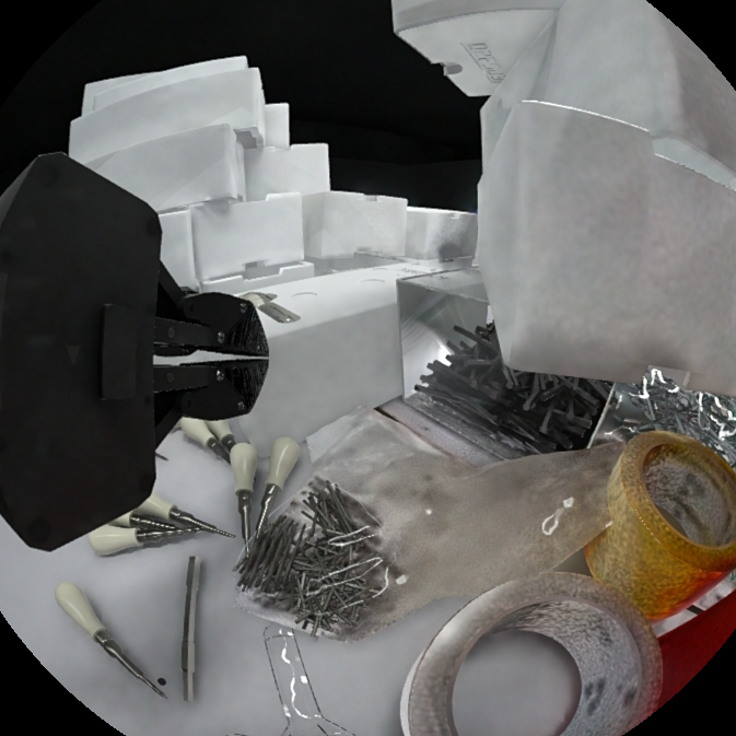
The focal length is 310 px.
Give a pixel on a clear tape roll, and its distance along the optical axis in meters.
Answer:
(552, 611), 0.088 meters

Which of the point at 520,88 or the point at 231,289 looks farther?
the point at 231,289

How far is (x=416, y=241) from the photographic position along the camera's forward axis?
1.820 ft

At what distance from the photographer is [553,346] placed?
0.106 meters

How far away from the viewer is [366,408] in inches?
11.56

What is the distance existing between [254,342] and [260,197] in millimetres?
452

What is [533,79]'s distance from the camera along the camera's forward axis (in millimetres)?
133

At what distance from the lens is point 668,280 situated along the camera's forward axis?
77 mm

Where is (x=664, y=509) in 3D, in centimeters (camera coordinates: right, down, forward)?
(18.5, 9.1, 11.6)

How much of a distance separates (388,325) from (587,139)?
0.231 metres

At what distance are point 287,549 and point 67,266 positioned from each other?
18.6 cm

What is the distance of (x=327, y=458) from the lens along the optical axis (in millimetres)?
248

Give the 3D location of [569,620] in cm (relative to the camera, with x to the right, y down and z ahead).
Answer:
(8.8, 11.4, 8.5)

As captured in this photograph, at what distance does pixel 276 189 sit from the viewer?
0.479m

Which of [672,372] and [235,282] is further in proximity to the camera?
[235,282]

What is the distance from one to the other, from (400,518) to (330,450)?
0.307 ft

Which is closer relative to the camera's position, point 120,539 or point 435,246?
point 120,539

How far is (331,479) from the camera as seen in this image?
22.4 centimetres
